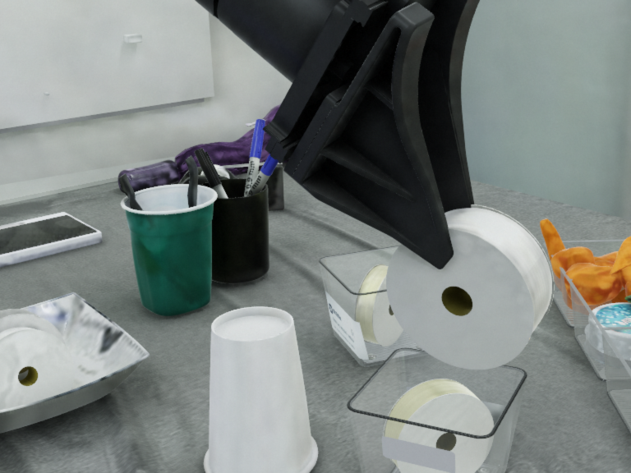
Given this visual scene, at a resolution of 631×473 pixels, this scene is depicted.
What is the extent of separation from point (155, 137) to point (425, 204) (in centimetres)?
115.9

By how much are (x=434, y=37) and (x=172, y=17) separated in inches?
44.47

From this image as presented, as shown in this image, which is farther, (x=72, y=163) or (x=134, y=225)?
(x=72, y=163)

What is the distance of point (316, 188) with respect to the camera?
1.382 ft

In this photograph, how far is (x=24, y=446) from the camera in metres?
0.725

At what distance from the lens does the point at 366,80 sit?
38.3 cm

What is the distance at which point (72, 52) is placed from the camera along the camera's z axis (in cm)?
138.9

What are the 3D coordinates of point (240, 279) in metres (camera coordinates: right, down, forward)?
(-0.085, 0.049, 1.031)

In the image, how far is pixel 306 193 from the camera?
1.379 meters

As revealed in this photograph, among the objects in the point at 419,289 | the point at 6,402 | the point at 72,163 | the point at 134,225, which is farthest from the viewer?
the point at 72,163

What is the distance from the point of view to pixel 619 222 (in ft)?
3.928

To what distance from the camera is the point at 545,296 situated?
42.3 cm

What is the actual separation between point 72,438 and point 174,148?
2.842 feet

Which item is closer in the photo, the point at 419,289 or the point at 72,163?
the point at 419,289

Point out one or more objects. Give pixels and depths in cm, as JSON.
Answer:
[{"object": "tablet", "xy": [43, 241], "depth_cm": 116.1}, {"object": "green cup", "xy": [179, 257], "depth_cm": 93.3}, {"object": "orange toy", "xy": [578, 263], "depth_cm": 88.6}, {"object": "white cup", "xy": [252, 381], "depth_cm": 63.8}, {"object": "white tape roll", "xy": [456, 326], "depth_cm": 43.7}]

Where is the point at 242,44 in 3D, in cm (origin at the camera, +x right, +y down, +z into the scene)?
(-12.6, -33.2, 157.5)

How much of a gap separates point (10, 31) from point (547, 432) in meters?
0.984

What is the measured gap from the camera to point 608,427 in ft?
2.367
